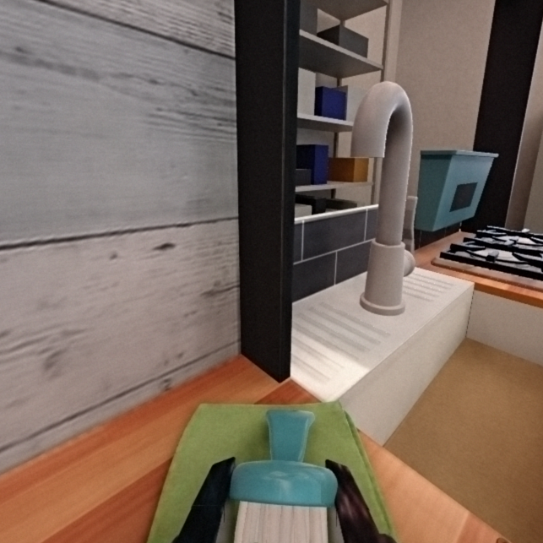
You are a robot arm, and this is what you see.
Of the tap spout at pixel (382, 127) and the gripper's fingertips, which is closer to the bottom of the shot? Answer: The gripper's fingertips
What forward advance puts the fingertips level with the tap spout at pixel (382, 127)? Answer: 9.8 cm
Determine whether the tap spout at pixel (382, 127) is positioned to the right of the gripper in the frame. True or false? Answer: True
